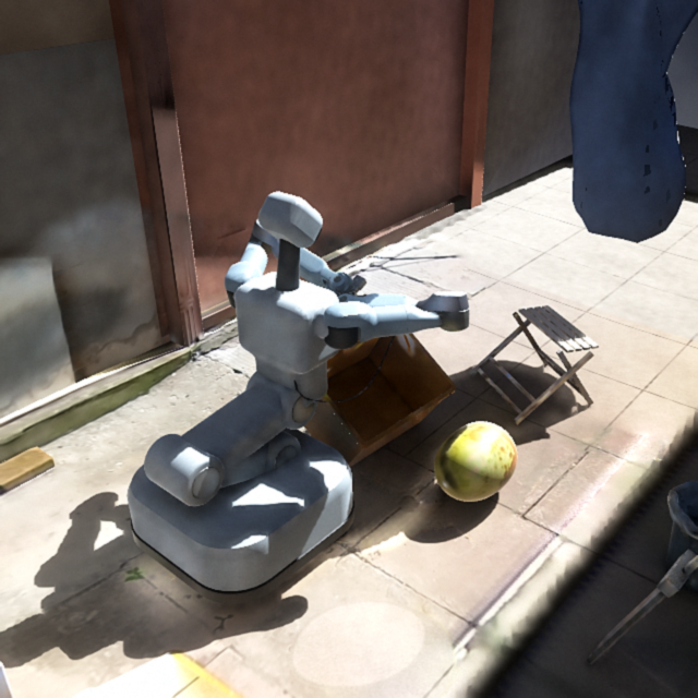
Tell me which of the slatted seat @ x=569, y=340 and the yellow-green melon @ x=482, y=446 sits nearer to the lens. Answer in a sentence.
Between the slatted seat @ x=569, y=340 and the yellow-green melon @ x=482, y=446, the one more in the foreground is the yellow-green melon.
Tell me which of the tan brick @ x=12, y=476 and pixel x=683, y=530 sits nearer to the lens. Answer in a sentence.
Between the tan brick @ x=12, y=476 and pixel x=683, y=530, the one more in the foreground is pixel x=683, y=530.
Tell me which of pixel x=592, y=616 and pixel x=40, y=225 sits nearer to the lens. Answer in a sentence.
Between pixel x=592, y=616 and pixel x=40, y=225, the one more in the foreground is pixel x=592, y=616.
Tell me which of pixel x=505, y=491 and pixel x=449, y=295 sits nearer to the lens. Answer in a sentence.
Between pixel x=505, y=491 and pixel x=449, y=295, the one more in the foreground is pixel x=449, y=295.
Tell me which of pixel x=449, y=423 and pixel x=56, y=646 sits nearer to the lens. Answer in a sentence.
Between pixel x=449, y=423 and pixel x=56, y=646, the one more in the foreground is pixel x=56, y=646.
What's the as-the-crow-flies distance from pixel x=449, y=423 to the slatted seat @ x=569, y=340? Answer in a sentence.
The Euclidean distance from pixel x=449, y=423 to the slatted seat @ x=569, y=340 measures 57 cm.
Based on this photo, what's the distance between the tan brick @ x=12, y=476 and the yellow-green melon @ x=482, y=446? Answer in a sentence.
The straight-line distance between the tan brick @ x=12, y=476 and the yellow-green melon @ x=482, y=446 is 167 cm.
